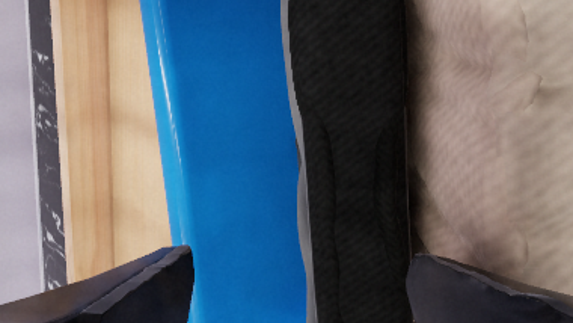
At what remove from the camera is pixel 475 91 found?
10.3 centimetres

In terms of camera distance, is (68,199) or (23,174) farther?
(23,174)

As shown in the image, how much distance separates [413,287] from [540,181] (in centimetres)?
4.2

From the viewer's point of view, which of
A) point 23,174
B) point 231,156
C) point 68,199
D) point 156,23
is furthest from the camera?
point 23,174

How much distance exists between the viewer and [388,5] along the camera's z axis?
0.435 feet

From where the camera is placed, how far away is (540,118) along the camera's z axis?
91 millimetres

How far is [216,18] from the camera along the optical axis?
0.283m

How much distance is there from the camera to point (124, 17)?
488 millimetres

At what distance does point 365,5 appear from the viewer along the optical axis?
0.133 meters

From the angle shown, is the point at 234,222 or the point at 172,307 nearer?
the point at 172,307

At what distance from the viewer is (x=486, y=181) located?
3.84 inches

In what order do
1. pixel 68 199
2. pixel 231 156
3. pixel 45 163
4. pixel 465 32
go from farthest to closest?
pixel 45 163
pixel 68 199
pixel 231 156
pixel 465 32

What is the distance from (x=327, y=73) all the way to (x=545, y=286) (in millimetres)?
70

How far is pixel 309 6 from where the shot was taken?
0.134 metres

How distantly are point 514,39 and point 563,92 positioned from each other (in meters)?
0.013

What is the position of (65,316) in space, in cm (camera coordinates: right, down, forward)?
(-2.5, 1.7, 6.0)

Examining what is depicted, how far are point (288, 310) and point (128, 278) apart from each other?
0.268 m

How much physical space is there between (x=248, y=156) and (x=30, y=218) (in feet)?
1.931

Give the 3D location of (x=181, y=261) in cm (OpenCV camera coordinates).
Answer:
(-2.1, 2.0, 11.0)

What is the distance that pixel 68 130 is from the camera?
509 mm

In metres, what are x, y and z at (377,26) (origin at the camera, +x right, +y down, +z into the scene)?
(0.023, -0.033, 0.134)

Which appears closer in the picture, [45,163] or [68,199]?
[68,199]

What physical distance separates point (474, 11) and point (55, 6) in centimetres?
45.8
